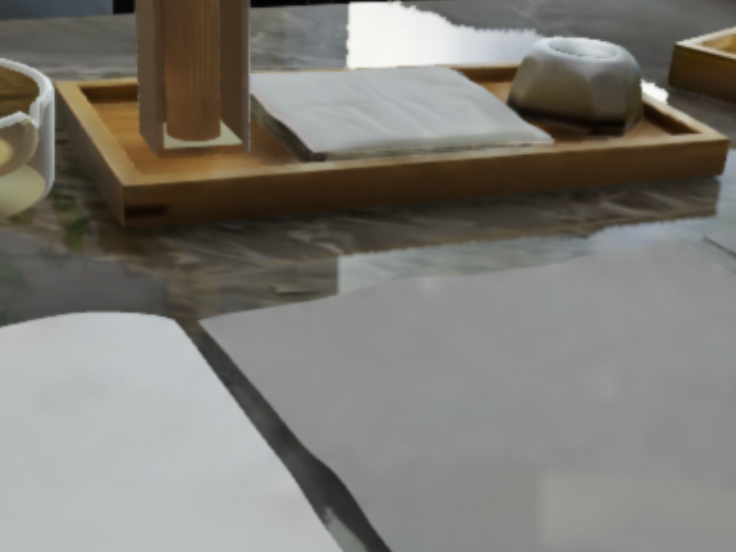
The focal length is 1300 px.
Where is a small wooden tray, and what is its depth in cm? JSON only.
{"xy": [226, 178], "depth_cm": 50.4}
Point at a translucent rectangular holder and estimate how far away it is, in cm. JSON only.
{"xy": [211, 27], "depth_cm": 52.5}
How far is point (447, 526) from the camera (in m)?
0.34
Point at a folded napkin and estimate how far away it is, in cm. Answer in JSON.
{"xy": [477, 121], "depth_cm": 57.4}
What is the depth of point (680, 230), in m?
0.55
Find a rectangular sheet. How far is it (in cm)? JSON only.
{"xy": [465, 443], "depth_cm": 37.3}
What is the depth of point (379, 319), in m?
0.45
